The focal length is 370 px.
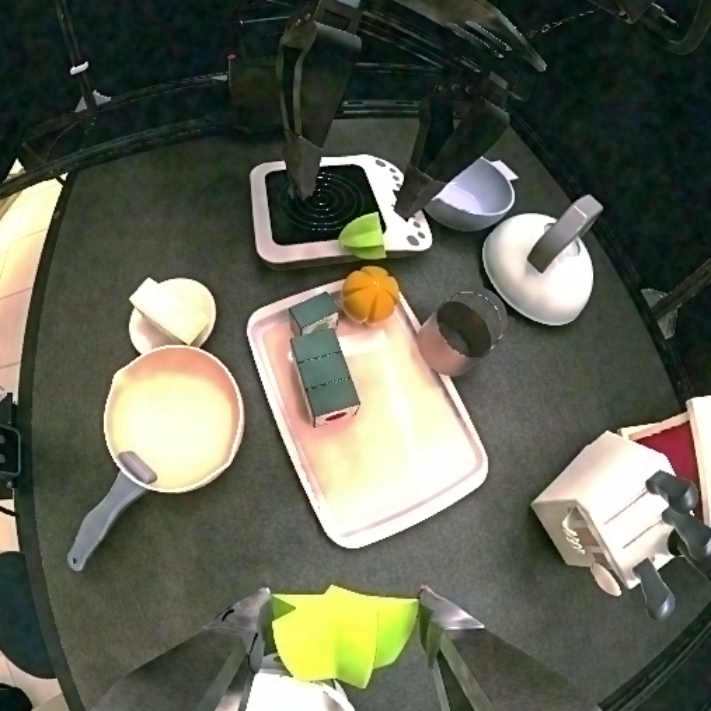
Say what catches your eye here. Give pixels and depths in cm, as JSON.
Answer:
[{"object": "white toy kettle", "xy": [519, 250], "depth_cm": 33.3}, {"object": "peach frying pan", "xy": [180, 398], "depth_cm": 29.0}, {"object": "green star shaped toy", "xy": [326, 630], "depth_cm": 8.5}, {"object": "green sushi slice", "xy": [310, 370], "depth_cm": 27.5}]

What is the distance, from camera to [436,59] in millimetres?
150

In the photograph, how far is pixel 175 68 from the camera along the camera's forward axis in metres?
0.466

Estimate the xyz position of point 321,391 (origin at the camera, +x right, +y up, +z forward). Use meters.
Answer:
(-0.025, -0.027, 0.269)

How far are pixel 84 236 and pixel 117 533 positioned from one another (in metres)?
0.338

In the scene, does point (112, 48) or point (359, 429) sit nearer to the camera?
point (359, 429)

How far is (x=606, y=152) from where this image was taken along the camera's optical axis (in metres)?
0.392

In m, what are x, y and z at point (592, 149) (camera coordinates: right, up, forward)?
(0.356, 0.305, 0.415)

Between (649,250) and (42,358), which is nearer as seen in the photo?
(42,358)

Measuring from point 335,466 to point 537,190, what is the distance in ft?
1.560

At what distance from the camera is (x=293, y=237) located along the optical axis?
33.0 centimetres

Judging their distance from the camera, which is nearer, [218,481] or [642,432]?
[218,481]

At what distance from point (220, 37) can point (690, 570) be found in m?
1.070

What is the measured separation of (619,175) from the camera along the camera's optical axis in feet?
1.270

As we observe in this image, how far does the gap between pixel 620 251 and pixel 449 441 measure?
0.390 m

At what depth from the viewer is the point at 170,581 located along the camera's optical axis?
23.1cm

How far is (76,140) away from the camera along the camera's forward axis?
1.643ft

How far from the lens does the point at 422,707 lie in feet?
0.678
